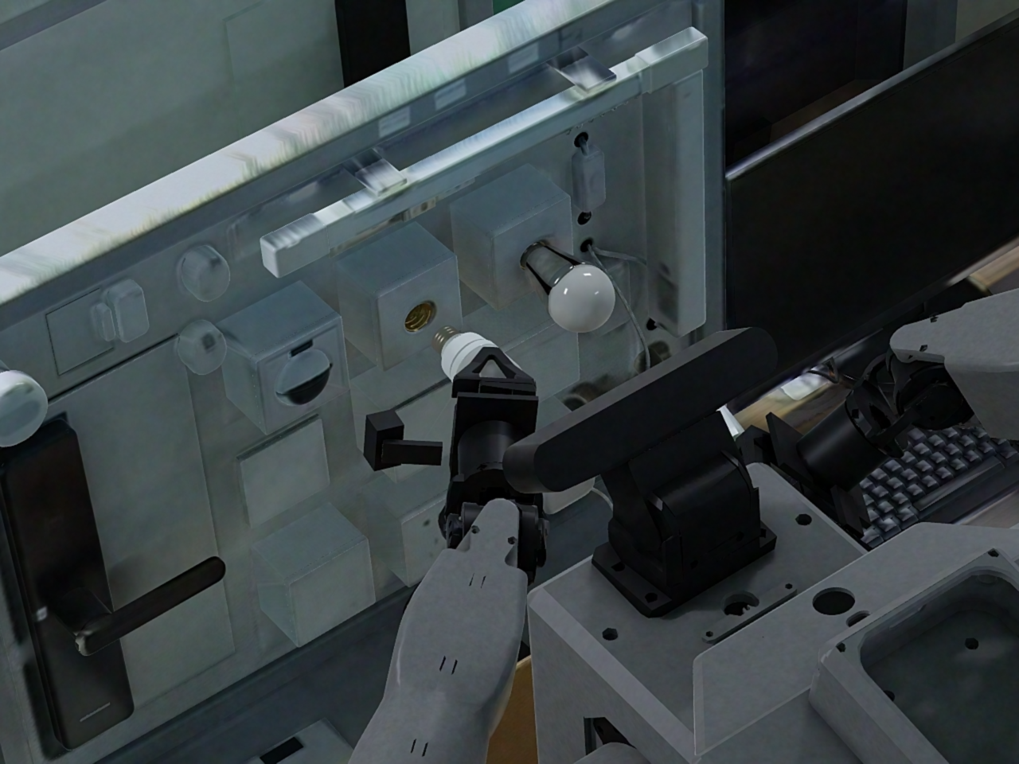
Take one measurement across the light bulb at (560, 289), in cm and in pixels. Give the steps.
Real span ≈ 5.4 cm
Edge pixels: (544, 306), (589, 261)
Span in the image = √((589 - 544)² + (306 - 261)²) = 64 px
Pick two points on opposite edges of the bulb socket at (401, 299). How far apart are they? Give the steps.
Real span ≈ 10.4 cm
Edge pixels: (372, 243), (427, 347)
Span in the image = √((427 - 372)² + (347 - 243)²) = 118 px
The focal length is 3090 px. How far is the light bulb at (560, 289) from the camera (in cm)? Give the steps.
Distance = focal length × real span / span in the image = 3090 × 5.4 / 64 = 260.7 cm
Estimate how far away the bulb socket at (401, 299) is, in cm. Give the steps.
Distance = focal length × real span / span in the image = 3090 × 10.4 / 118 = 272.3 cm
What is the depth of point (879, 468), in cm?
312.6
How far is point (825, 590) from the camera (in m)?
1.732
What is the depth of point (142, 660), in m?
2.762
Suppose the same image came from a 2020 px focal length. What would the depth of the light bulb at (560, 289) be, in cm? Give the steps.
Distance = focal length × real span / span in the image = 2020 × 5.4 / 64 = 170.4 cm
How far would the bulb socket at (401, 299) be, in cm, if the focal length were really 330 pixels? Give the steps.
Distance = focal length × real span / span in the image = 330 × 10.4 / 118 = 29.1 cm
